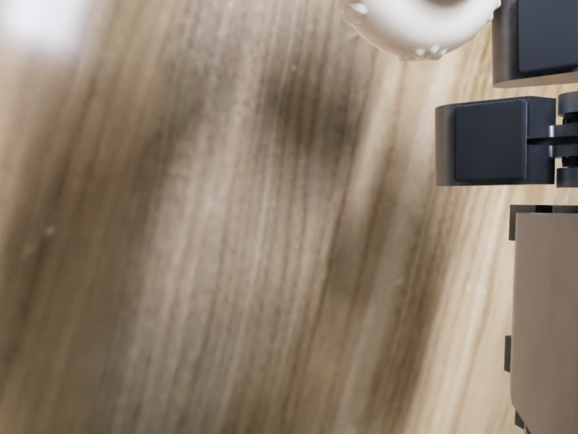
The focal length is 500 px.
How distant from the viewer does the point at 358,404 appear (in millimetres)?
223

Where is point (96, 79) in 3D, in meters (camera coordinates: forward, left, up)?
(0.165, 0.061, 0.044)

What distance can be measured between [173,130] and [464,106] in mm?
97

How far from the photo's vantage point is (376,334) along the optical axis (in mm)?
221

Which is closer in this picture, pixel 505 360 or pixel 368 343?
pixel 505 360

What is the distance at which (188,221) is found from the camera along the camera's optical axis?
7.19 inches

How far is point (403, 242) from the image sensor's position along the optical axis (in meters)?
0.220

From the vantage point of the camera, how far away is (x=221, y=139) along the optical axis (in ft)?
0.600

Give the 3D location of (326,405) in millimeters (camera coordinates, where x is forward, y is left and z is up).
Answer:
(217, -17, -83)

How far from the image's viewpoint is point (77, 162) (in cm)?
16.6

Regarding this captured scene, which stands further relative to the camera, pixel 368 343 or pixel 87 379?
pixel 368 343

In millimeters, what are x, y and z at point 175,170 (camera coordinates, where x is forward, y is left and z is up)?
(178, 40, 16)

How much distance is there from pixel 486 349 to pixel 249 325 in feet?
0.428

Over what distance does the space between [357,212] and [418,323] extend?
0.064 m

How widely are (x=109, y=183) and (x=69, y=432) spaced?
89mm

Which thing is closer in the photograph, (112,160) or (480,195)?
(112,160)

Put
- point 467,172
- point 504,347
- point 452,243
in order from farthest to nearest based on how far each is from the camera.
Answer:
1. point 504,347
2. point 452,243
3. point 467,172

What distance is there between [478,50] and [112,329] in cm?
19.0

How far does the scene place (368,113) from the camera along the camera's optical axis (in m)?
0.204

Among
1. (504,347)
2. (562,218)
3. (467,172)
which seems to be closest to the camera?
(562,218)

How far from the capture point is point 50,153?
163 mm

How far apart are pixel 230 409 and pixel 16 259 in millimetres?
97

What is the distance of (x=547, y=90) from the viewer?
240mm
